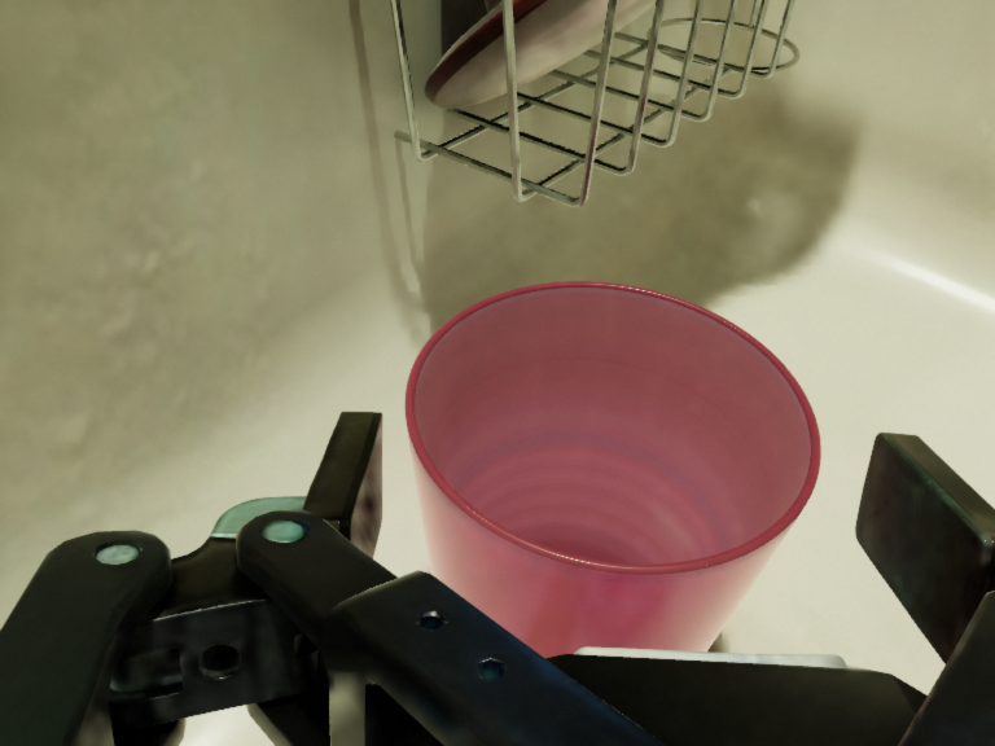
### Based on the hand-eye camera, up or down to aim at the wire sink caddy?
up

### Which one is closer to the fingertips here, the spot at 569,124 or the spot at 368,321?
the spot at 368,321

### left or right of the jaws: the spot at 158,26
left

### How far must the end effector move forward until its tips are level with the wire sink caddy (cm)? Roughly is fine.
4 cm

### How much do I need to move up or down, in my own frame, to center the gripper on the spot at 158,26 (cm)? Roughly is fine.
up by 7 cm

